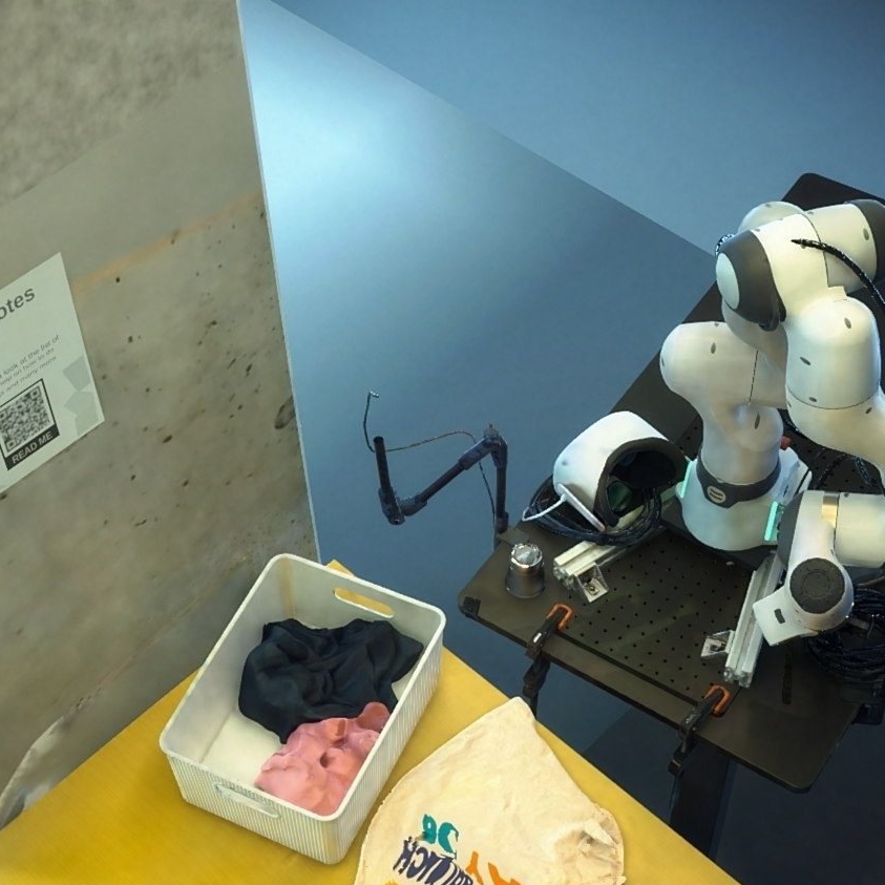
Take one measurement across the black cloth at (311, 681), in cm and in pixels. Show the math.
True span: about 24.5 cm
Edge pixels: (241, 681), (398, 681)
Apparent span = 398 - 241 = 157 px
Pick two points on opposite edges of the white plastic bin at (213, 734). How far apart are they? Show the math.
True span: about 40.8 cm
Edge pixels: (237, 823), (368, 582)
Apparent span = sqrt((368 - 237)^2 + (823 - 582)^2) = 274 px
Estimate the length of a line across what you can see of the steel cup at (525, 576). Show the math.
True span: about 8.8 cm
Edge pixels: (525, 543), (525, 598)
Apparent span = 598 - 543 = 55 px
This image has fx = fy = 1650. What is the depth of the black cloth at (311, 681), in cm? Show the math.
Depth = focal length * true span / apparent span = 1650 * 24.5 / 157 = 257.5 cm
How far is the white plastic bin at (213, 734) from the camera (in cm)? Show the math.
Depth = focal length * true span / apparent span = 1650 * 40.8 / 274 = 245.7 cm
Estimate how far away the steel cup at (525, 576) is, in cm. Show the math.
Depth = focal length * true span / apparent span = 1650 * 8.8 / 55 = 264.0 cm
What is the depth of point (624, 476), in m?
2.618
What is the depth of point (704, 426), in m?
2.388
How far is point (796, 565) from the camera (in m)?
2.126
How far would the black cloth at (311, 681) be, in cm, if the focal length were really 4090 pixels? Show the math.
Depth = focal length * true span / apparent span = 4090 * 24.5 / 157 = 638.2 cm
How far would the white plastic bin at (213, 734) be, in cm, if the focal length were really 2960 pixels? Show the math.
Depth = focal length * true span / apparent span = 2960 * 40.8 / 274 = 440.8 cm
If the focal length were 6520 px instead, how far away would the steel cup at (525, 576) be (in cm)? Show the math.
Depth = focal length * true span / apparent span = 6520 * 8.8 / 55 = 1043.2 cm
